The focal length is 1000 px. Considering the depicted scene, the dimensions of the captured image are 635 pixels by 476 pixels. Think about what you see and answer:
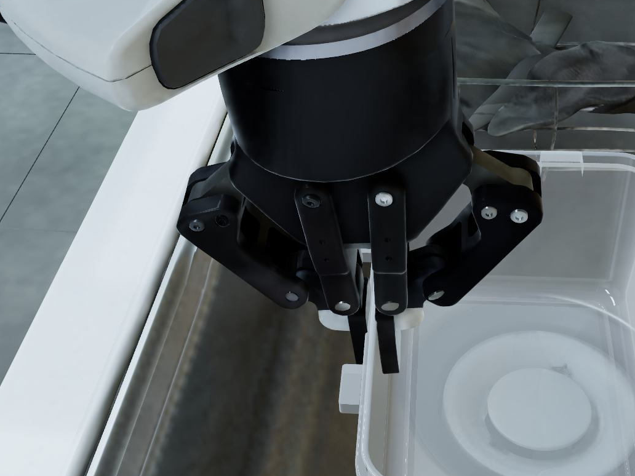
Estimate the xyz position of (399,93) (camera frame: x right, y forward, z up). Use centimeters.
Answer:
(2.3, 28.3, 4.1)

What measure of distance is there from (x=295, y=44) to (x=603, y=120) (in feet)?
2.347

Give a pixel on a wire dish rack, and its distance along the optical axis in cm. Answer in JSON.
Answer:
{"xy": [465, 81], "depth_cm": 67.7}

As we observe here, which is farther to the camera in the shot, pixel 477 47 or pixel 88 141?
pixel 88 141

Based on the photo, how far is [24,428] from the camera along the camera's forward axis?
18.60 inches

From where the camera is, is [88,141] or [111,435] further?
[88,141]

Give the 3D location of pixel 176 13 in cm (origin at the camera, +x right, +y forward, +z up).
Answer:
(-3.2, 22.6, 5.1)

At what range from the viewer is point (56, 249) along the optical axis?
6.060 feet

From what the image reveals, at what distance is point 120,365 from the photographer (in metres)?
0.499

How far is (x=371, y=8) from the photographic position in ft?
0.834

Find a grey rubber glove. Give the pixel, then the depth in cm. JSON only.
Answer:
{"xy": [547, 25], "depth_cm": 88.4}

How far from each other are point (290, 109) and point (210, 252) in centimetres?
9.3

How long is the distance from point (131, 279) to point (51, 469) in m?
0.121

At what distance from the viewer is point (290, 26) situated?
246 mm

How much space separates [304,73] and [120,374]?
0.874 feet

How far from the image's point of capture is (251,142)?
305mm

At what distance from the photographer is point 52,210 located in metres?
1.930

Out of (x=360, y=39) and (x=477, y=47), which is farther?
(x=477, y=47)

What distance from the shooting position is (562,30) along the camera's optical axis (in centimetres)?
88.1
